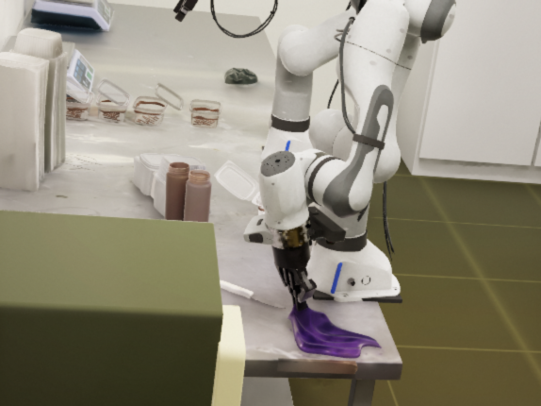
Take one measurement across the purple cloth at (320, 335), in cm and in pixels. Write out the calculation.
Real size ≈ 17.3 cm
Edges: (287, 318), (359, 356)
Apparent size = sqrt((359 - 287)^2 + (356 - 318)^2) = 81 px
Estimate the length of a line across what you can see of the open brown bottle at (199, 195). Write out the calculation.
Real size ≈ 5.8 cm
Edges: (185, 194), (211, 196)
Apparent size = sqrt((211 - 185)^2 + (196 - 194)^2) = 26 px
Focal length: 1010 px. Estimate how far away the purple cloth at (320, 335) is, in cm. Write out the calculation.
Distance from the camera = focal length * real size / apparent size = 1010 * 17.3 / 81 = 215.7 cm
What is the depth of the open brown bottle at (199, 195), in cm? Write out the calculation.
Distance from the camera = focal length * real size / apparent size = 1010 * 5.8 / 26 = 225.3 cm
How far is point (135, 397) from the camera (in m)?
1.216
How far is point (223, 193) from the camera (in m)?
2.723
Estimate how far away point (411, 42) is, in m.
2.078
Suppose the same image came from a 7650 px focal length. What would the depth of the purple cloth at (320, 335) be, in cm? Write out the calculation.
Distance from the camera = focal length * real size / apparent size = 7650 * 17.3 / 81 = 1633.9 cm
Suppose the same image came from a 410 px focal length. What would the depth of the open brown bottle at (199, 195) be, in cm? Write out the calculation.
Distance from the camera = focal length * real size / apparent size = 410 * 5.8 / 26 = 91.5 cm
